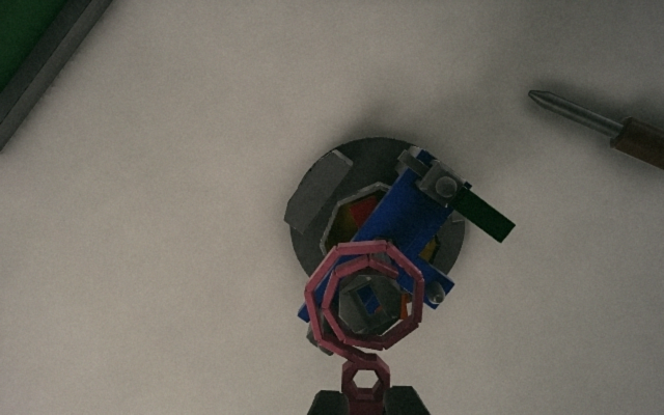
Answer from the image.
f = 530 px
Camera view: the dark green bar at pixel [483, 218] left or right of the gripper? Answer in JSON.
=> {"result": "right"}
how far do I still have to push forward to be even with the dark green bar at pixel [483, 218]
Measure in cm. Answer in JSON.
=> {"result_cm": 3.7}
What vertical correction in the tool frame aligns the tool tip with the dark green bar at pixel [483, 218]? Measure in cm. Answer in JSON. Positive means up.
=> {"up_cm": 3.7}
